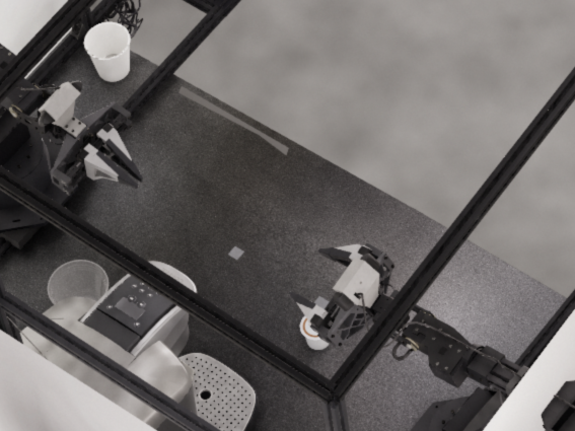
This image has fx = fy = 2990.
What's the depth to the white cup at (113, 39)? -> 4.99m
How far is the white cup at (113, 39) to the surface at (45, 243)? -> 0.39m
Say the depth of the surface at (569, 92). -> 3.64m
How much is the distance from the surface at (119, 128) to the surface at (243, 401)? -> 0.46m
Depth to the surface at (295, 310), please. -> 4.73m
